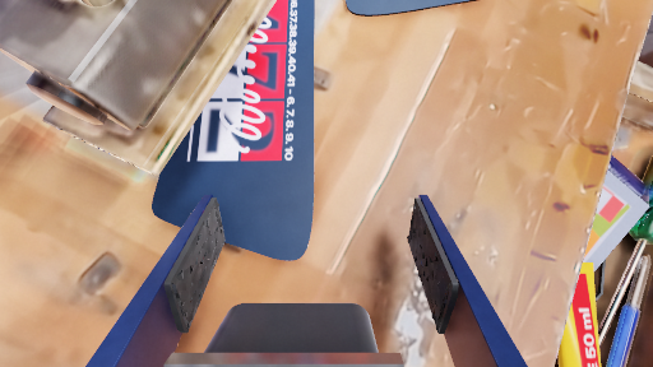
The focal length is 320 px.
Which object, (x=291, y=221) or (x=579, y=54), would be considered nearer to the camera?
(x=291, y=221)

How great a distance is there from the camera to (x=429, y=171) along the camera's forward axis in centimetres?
18.7

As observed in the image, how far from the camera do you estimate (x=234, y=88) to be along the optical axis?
7.76 inches

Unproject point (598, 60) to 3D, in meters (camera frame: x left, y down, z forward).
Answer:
(-0.173, -0.078, 0.206)

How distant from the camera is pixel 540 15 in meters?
0.214

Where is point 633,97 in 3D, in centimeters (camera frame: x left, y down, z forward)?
(-27.3, -7.7, 28.9)

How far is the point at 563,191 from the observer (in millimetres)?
184

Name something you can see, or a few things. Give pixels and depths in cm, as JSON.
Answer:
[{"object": "blue pen", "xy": [625, 324], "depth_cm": 25.7}]

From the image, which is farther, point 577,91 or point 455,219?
point 577,91

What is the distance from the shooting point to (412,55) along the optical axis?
206mm

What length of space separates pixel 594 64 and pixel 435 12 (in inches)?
4.15

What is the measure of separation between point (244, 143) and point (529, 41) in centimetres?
19.3

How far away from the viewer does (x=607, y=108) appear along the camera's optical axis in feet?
0.648

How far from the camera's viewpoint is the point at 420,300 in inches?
6.68

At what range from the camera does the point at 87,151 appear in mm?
189

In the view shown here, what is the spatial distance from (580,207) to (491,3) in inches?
5.59

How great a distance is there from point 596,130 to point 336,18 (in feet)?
0.572

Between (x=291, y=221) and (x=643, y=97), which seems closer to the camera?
(x=291, y=221)
